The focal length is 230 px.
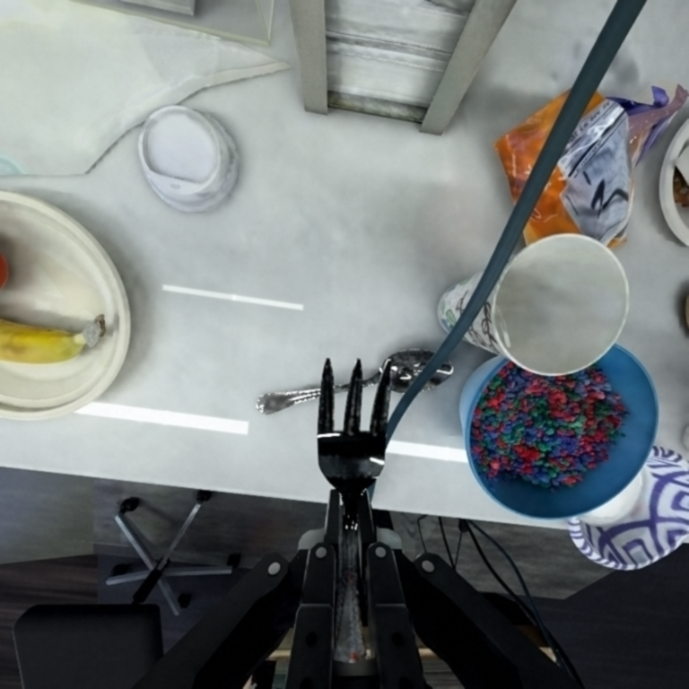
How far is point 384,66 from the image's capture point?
19.0 centimetres

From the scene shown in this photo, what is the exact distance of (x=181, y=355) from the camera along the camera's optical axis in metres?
0.257

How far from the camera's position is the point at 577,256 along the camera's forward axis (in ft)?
0.505

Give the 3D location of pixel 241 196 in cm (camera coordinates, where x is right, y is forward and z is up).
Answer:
(-10.6, 23.7, 15.3)

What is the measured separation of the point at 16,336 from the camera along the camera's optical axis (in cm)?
21.6

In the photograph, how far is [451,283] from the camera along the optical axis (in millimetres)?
253

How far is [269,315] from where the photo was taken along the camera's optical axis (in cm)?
25.3

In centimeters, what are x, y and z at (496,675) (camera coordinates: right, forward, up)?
(5.0, 7.6, -10.9)

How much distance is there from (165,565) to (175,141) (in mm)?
1724

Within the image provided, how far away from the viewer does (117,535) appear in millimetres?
1239

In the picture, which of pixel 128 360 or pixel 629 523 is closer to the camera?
pixel 128 360

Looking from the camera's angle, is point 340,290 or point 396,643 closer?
point 396,643

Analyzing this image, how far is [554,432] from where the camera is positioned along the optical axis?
24.1 centimetres

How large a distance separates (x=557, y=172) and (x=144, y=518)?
6.402ft

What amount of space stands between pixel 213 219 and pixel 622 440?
0.467 metres

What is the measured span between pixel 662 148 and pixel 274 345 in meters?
0.461

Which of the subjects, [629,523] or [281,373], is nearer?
[281,373]
